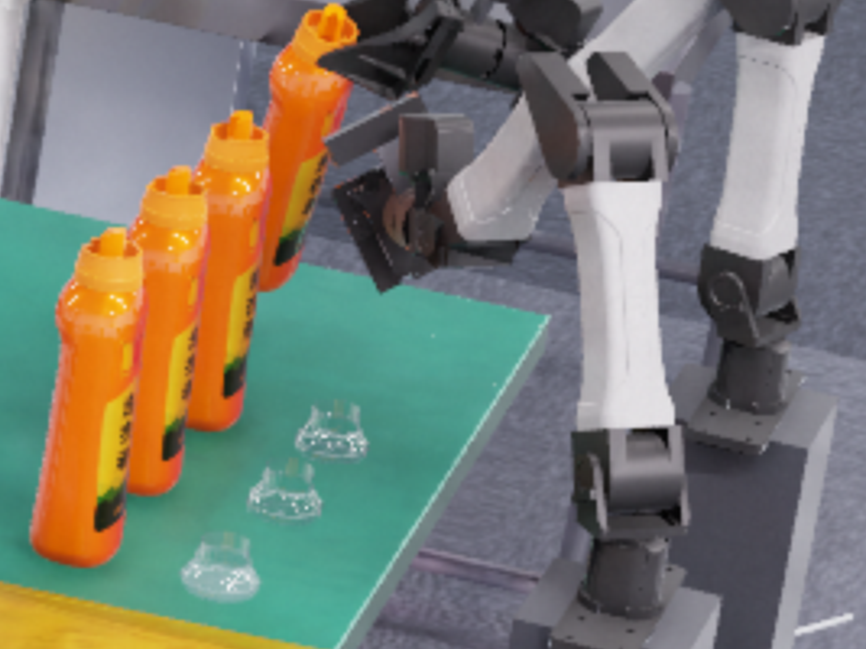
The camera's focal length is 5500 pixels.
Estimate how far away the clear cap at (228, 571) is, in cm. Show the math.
Real span ≈ 5.9 cm
Edges: (197, 551), (258, 590)
Span in pixels = √((258 − 197)² + (590 − 551)²) = 72 px
Distance = focal length × real span / span in pixels = 5500 × 5.9 / 72 = 450.7 cm
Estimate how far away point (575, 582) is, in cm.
441.8
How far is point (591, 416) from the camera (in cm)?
434.0
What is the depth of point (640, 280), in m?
4.33
